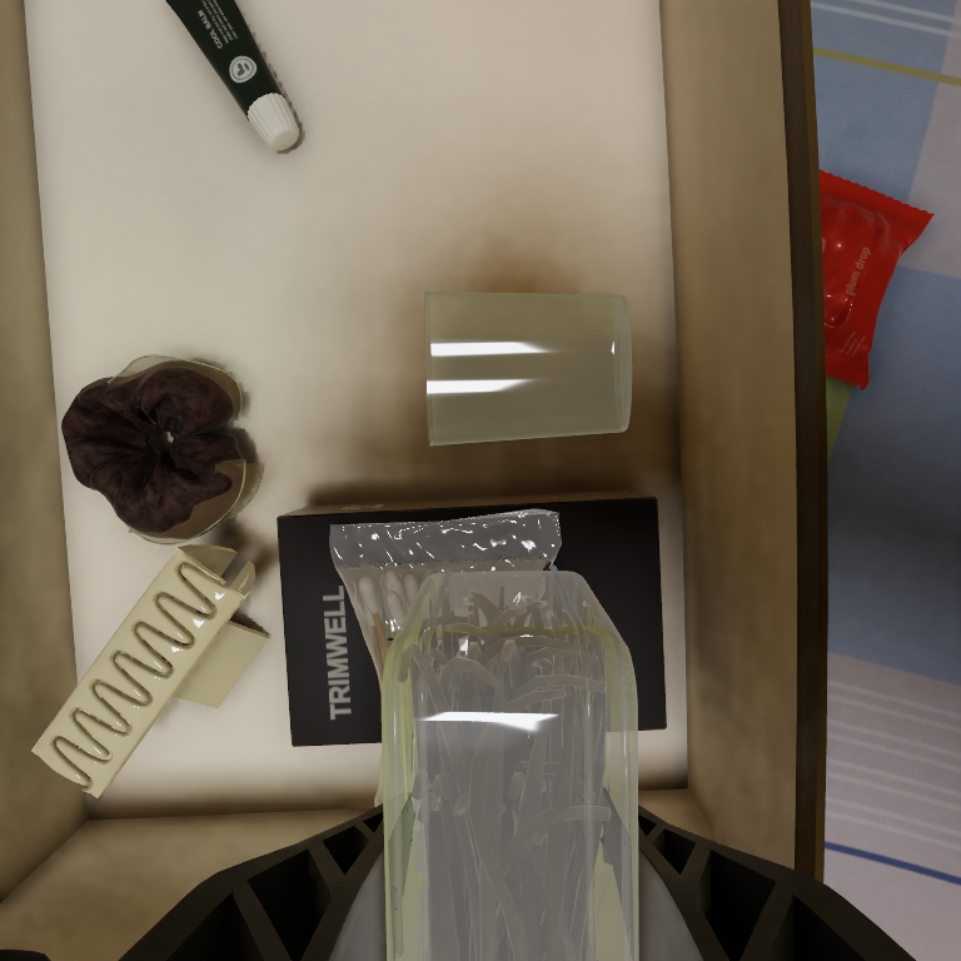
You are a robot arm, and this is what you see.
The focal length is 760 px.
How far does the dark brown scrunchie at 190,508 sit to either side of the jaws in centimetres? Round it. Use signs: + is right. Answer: -11
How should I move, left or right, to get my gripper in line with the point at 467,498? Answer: left
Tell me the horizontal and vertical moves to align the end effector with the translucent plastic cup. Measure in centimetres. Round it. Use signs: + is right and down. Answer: (1, -9)
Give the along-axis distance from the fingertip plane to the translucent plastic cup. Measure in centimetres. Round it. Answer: 15
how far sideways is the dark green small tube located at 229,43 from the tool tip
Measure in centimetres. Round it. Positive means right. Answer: -10
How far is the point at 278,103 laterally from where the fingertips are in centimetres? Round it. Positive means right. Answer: -8
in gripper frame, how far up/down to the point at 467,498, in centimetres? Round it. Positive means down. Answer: -4
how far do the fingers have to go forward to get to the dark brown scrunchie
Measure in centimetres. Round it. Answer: 14
